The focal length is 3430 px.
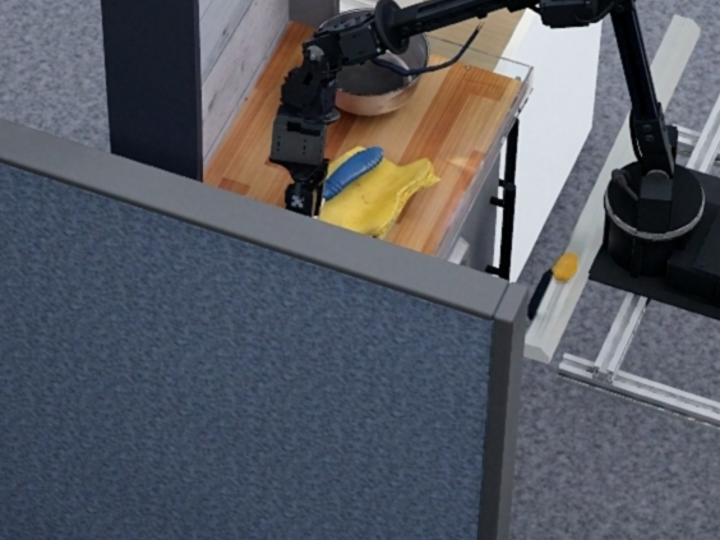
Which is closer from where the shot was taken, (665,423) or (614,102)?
(665,423)

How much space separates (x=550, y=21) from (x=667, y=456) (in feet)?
3.271

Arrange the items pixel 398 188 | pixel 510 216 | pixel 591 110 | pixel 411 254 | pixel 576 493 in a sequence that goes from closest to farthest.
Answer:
1. pixel 411 254
2. pixel 398 188
3. pixel 510 216
4. pixel 576 493
5. pixel 591 110

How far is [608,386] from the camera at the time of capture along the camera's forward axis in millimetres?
3210

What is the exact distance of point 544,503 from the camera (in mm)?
3836

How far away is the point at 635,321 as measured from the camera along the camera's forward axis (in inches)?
127.17

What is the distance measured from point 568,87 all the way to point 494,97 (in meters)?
0.544

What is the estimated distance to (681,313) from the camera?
4014 mm

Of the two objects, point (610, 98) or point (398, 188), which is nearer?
point (398, 188)

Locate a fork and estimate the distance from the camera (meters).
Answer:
(360,167), 3.317 meters

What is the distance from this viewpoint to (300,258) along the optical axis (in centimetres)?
297.8

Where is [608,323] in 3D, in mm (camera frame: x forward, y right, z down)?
(4002, 290, 63)

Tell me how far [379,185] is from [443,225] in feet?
0.246

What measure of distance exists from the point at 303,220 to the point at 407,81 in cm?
46.1

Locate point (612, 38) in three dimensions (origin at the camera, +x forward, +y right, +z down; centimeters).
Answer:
(429.6, 31.6, -28.9)

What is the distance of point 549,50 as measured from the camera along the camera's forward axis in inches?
148.82

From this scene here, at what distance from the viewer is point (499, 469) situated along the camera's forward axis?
309.1 cm

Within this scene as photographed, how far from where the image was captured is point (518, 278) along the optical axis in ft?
13.267
